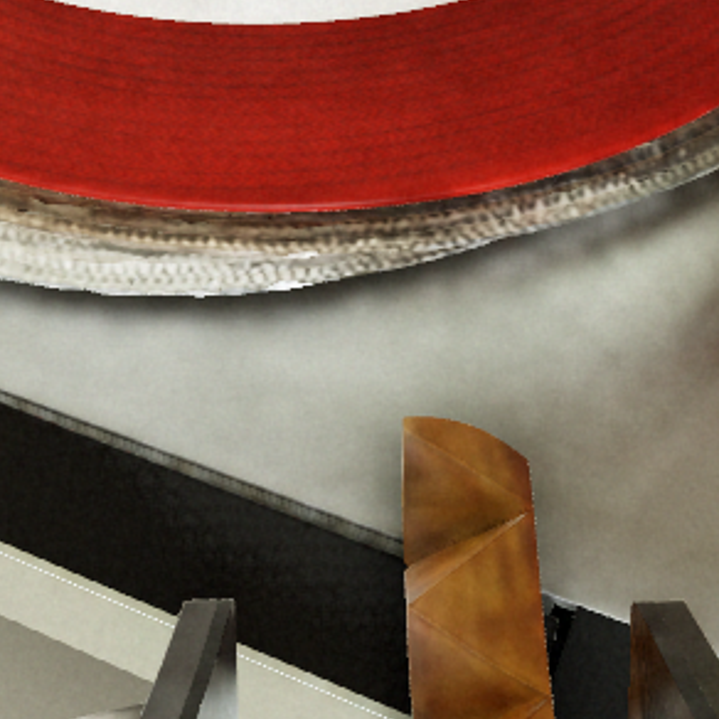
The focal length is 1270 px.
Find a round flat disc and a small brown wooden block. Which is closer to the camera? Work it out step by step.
Round flat disc: at (129, 274), depth ~ 28.9 cm
Small brown wooden block: at (459, 690), depth ~ 21.8 cm
Depths: 21.8 < 28.9
Closer: small brown wooden block
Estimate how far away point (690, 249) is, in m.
0.301
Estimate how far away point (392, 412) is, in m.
0.272
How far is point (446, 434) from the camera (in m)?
0.239
